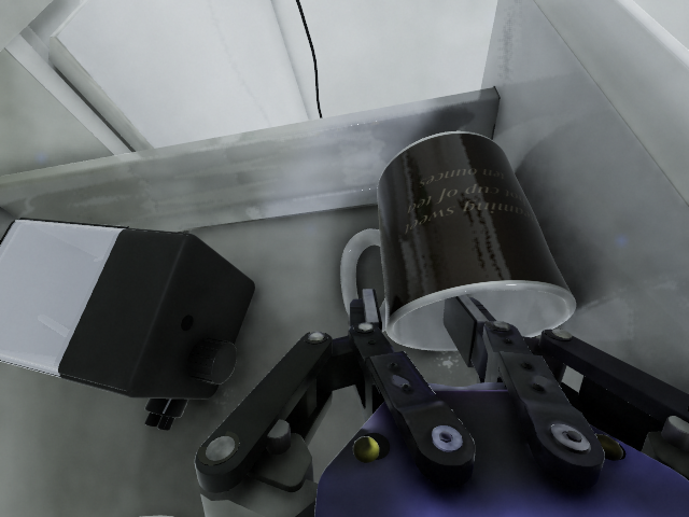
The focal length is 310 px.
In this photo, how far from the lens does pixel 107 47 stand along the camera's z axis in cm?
24.8

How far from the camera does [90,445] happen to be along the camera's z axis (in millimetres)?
209

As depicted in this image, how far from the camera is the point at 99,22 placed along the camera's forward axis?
24.4 cm

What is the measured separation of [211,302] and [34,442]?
0.167m

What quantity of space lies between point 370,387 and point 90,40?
1.035ft

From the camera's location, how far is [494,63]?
20.9 cm

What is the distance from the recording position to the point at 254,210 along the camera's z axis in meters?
0.279

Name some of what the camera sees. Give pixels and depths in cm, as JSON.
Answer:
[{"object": "rectangular container", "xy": [36, 334], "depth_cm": 16.9}, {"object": "brown mug", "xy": [480, 233], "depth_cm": 13.7}]

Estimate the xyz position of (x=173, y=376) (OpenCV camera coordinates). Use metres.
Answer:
(-0.093, 0.064, 0.171)

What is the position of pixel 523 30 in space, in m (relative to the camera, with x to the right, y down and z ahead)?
(0.095, -0.121, 0.166)

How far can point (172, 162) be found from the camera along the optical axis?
9.64 inches

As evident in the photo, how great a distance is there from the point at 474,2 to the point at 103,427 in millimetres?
951

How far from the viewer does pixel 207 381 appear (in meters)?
0.182

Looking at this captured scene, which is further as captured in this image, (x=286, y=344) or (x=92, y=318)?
(x=286, y=344)

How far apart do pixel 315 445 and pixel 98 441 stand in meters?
0.150

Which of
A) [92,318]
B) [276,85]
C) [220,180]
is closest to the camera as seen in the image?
[92,318]

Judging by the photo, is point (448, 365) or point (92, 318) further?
point (448, 365)

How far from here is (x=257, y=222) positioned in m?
0.282
